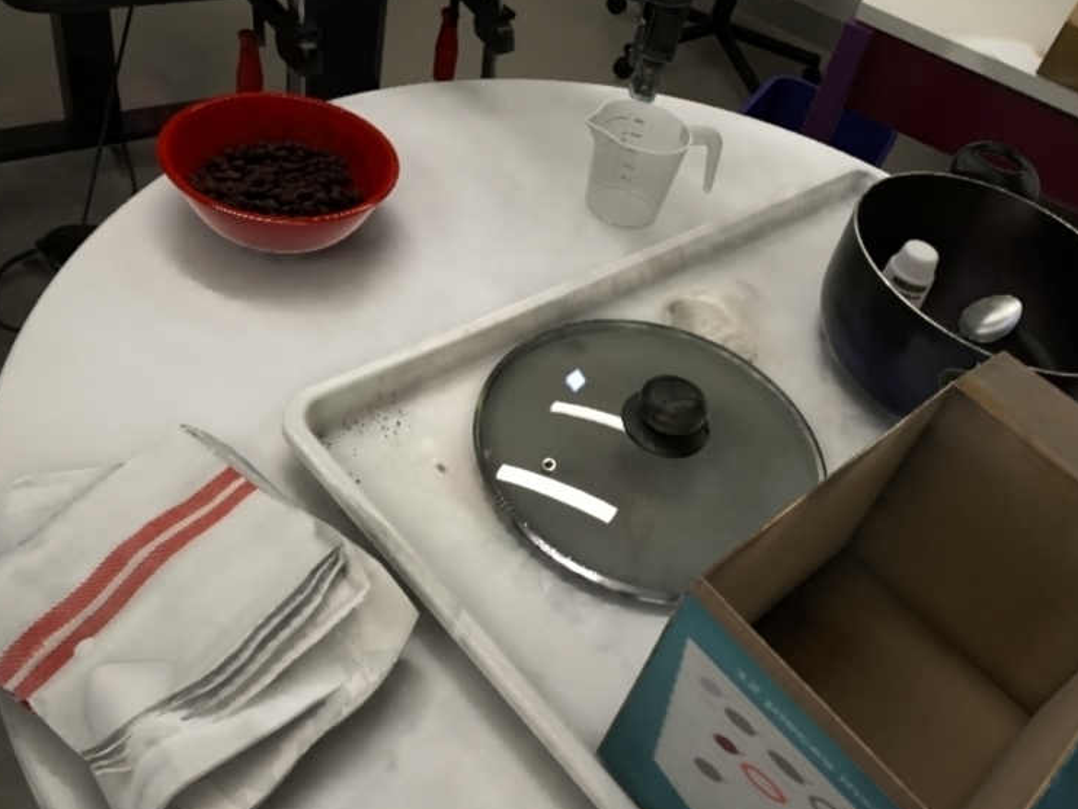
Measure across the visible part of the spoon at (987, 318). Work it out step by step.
True span ≈ 5.0 cm
Edges: (960, 318), (1017, 318)
Span in the image = 1017 − 960 = 57 px
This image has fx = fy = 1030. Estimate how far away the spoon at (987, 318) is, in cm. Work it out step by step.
Depth = focal length × true span / span in the image = 1030 × 5.0 / 57 = 90.4 cm
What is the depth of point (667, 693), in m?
0.475
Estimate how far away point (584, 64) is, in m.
2.677
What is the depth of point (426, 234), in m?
0.814
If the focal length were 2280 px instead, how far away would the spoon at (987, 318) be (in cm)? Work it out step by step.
Depth = focal length × true span / span in the image = 2280 × 5.0 / 57 = 200.0 cm
